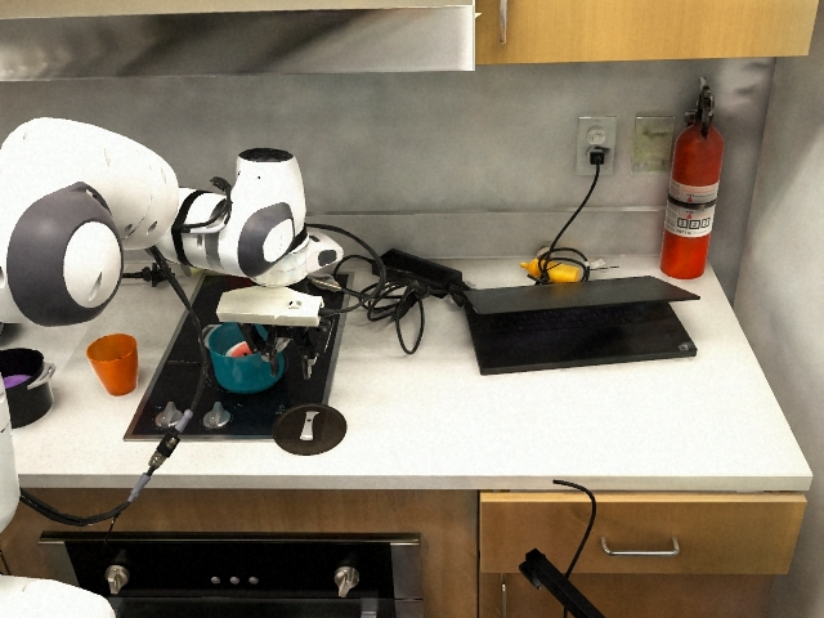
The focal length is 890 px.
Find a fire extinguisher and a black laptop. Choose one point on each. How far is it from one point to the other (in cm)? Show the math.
Fire extinguisher: at (688, 219), depth ~ 159.6 cm
Black laptop: at (504, 319), depth ~ 154.8 cm
Gap in the image plane ~ 38.1 cm
Depth gap = 159.6 - 154.8 = 4.8 cm
Total distance = sqrt(gap in the image plane**2 + depth gap**2) = sqrt(38.1**2 + 4.8**2) = 38.4 cm
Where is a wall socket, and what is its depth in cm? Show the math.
Location: (596, 133)
Edges: (576, 144), (613, 146)
Span in pixels = sqrt((613 - 576)**2 + (146 - 144)**2) = 37 px
Physical span ~ 6.8 cm
Distance from the camera = focal length * physical span / span in pixels = 890 * 6.8 / 37 = 163.6 cm
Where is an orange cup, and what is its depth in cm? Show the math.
Location: (119, 375)
Edges: (112, 334), (112, 395)
Span in pixels = 395 - 334 = 61 px
Physical span ~ 9.8 cm
Distance from the camera = focal length * physical span / span in pixels = 890 * 9.8 / 61 = 143.0 cm
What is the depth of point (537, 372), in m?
1.441
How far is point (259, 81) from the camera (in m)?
1.606
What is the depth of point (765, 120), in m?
1.602
